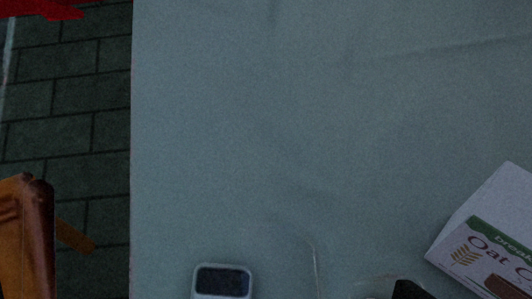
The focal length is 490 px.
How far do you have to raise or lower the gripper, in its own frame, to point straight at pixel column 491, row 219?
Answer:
6.6 inches down
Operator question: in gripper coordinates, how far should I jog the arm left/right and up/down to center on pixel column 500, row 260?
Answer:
10.3 inches right; 8.7 inches down
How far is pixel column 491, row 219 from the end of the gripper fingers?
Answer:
Around 15.4 inches
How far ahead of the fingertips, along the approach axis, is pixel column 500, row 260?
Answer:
Around 10.7 inches
